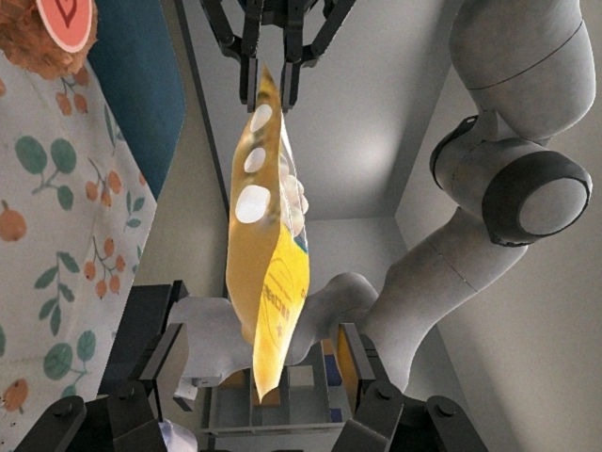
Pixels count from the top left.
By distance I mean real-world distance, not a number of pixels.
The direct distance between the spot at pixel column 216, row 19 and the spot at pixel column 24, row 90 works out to 17.0 cm.
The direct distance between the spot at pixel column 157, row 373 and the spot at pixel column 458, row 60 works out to 41.9 cm.
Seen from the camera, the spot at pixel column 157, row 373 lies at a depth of 11.2 cm.
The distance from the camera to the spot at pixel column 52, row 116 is 26.0 cm.
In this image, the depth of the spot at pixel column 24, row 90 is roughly 23.1 cm.
